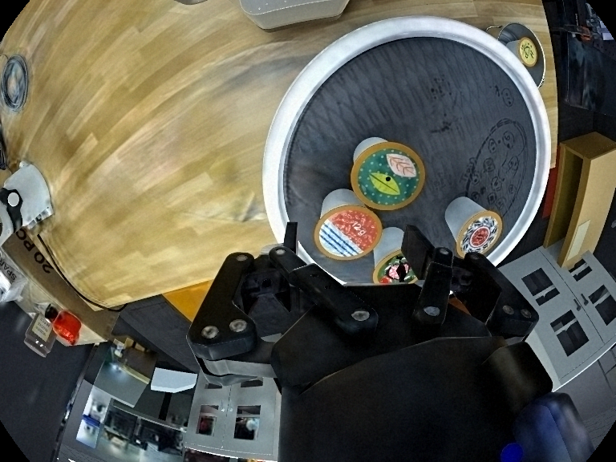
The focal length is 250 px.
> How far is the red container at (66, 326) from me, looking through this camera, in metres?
0.558 m.
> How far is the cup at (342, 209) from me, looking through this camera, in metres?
0.170 m.
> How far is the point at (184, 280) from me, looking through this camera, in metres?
0.558 m.
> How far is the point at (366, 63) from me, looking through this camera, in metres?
0.148 m.
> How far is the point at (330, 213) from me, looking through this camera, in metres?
0.172 m.
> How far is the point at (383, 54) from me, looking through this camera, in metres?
0.143 m.
